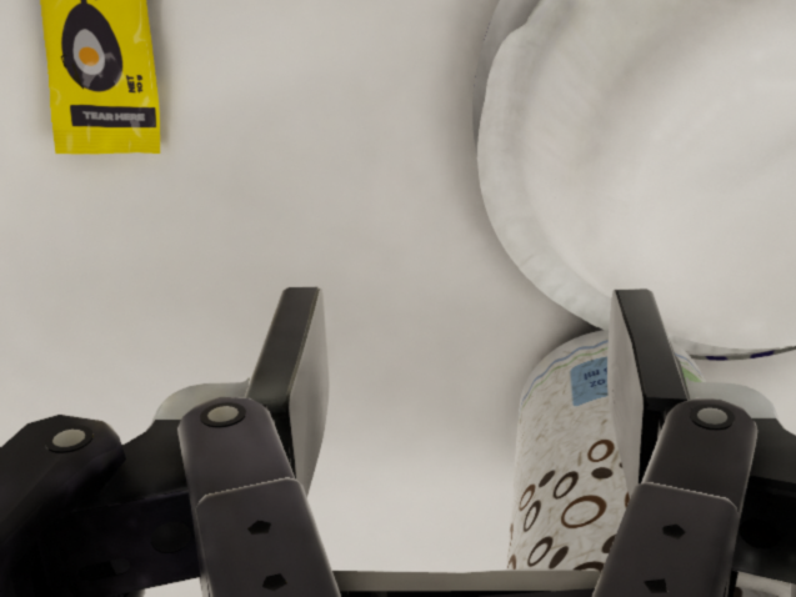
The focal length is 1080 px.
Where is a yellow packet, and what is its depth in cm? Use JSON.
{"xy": [116, 31], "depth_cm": 28.0}
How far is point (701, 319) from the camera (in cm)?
28.4
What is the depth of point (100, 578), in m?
0.138
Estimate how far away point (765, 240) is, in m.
0.273
